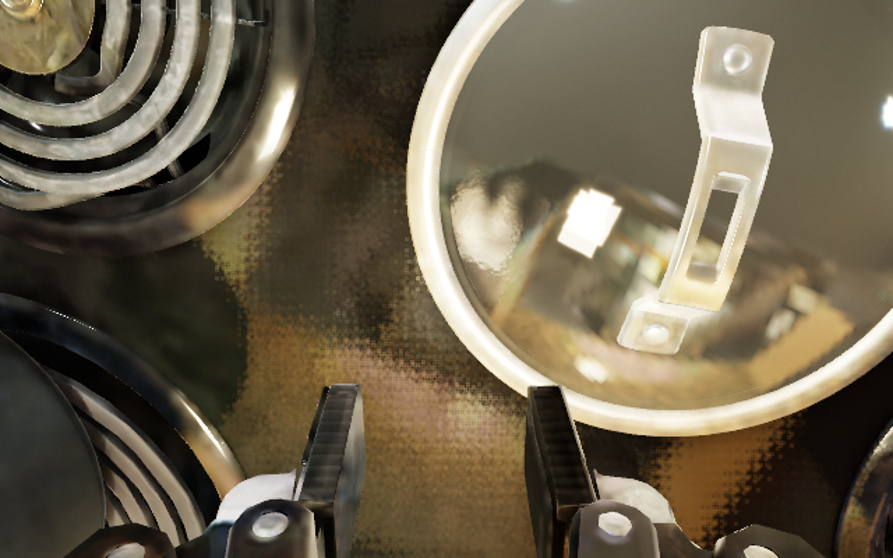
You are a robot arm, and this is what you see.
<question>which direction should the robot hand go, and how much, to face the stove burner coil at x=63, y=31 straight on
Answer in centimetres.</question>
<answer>Just 12.5 cm left and 7.6 cm up.</answer>
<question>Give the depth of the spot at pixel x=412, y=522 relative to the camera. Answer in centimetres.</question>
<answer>I'd estimate 28.0 cm.</answer>
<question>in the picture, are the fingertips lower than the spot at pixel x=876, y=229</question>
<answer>Yes.</answer>
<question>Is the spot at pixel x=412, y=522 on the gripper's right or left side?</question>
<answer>My answer: left.</answer>
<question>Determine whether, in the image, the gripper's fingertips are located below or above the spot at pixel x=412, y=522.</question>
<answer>In the image, the gripper's fingertips are above the spot at pixel x=412, y=522.</answer>
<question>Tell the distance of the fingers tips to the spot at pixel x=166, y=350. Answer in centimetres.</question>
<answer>I'd put it at 16.9 cm.</answer>
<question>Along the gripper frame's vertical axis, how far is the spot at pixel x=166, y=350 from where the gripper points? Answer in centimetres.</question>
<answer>It's 4.5 cm down in the gripper's frame.</answer>
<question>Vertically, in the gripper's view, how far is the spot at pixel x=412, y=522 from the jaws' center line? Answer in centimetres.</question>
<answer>Nudge it 11.8 cm down.</answer>
